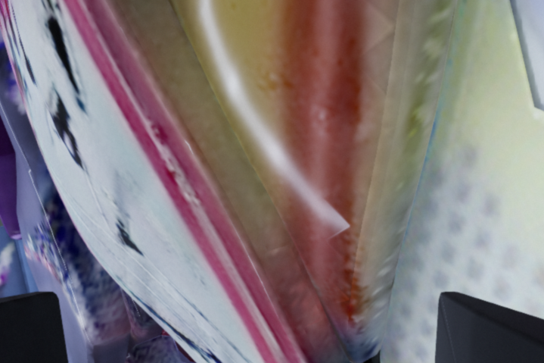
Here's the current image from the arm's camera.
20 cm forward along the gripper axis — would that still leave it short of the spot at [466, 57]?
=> No.
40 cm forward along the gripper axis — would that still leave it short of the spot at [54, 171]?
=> No.
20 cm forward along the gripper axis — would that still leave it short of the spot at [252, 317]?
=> No.
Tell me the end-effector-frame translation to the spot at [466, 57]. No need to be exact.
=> Shift 0.06 m to the right, 0.04 m up and 0.11 m forward.
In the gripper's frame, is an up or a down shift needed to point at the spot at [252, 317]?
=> You'd move down.
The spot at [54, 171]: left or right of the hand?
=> I'd say left.
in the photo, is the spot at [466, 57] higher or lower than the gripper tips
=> In the photo, the spot at [466, 57] appears higher than the gripper tips.
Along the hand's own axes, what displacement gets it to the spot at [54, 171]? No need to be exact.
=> Measured from the fingertips in the gripper frame, the spot at [54, 171] lies 0.18 m to the left, 0.04 m down and 0.26 m forward.
